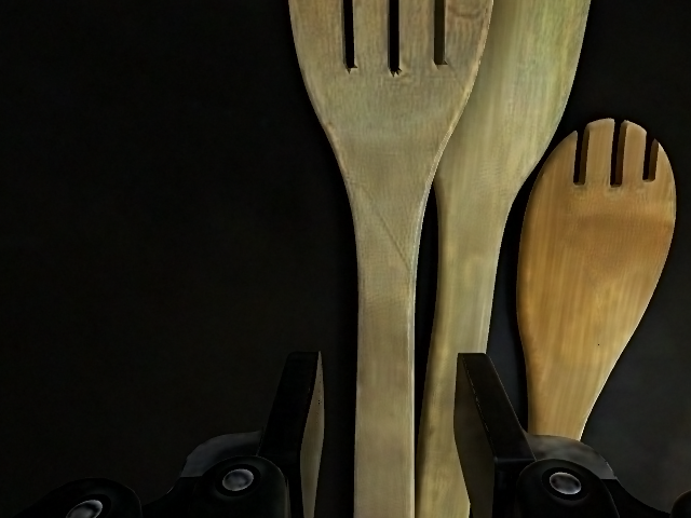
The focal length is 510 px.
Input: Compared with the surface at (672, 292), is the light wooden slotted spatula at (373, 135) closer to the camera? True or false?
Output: True
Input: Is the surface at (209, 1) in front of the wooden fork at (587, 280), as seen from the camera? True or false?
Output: True
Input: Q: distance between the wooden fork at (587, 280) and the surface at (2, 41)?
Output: ~20.0 cm
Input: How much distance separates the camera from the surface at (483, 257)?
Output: ~17.1 cm
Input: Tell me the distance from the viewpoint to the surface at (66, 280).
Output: ~16.7 cm
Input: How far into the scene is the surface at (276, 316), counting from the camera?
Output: ~17.7 cm
